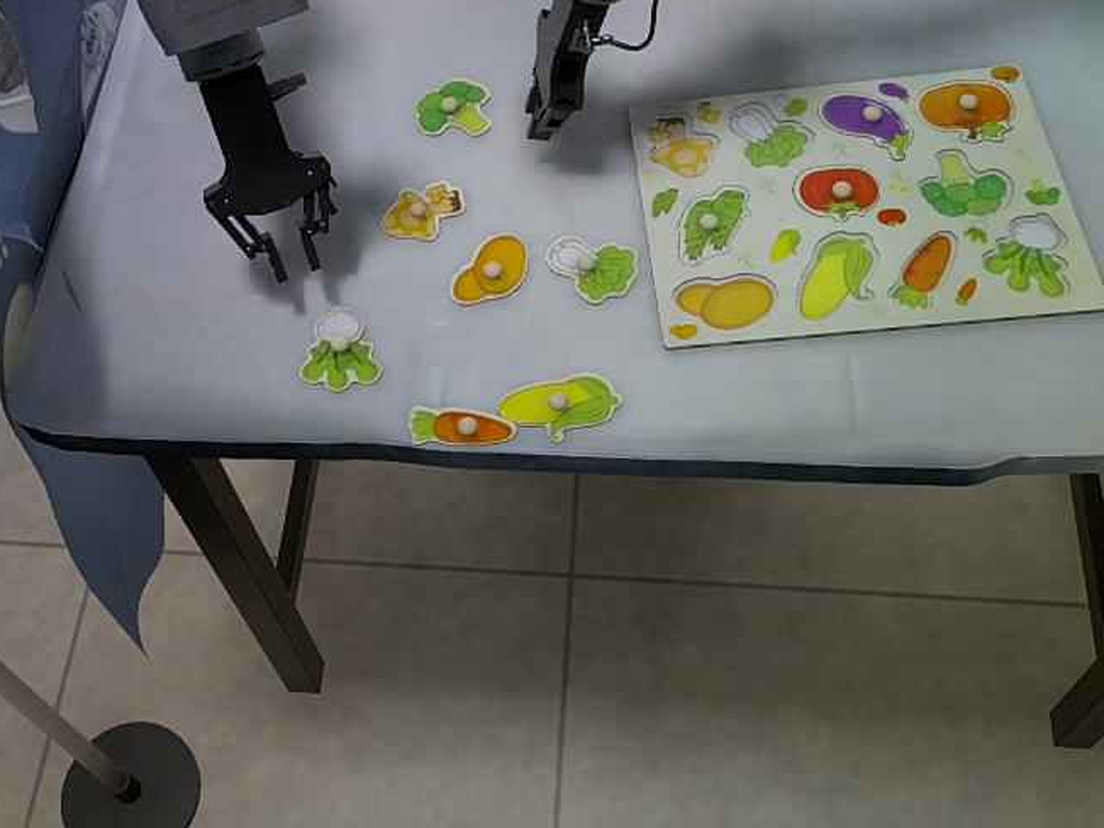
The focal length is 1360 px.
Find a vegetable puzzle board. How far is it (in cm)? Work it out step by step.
Location: (962, 263)
Opposite edges: (646, 233), (1064, 187)
Size in pixels = sqrt((1064 - 646)^2 + (233 - 187)^2) = 421 px
Actual size: about 30.0 cm
Distance from the camera = focal length * actual size / size in pixels = 1360 * 30.0 / 421 = 96.9 cm
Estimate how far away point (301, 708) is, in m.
1.60
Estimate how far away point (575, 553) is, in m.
1.67
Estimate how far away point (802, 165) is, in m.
1.01
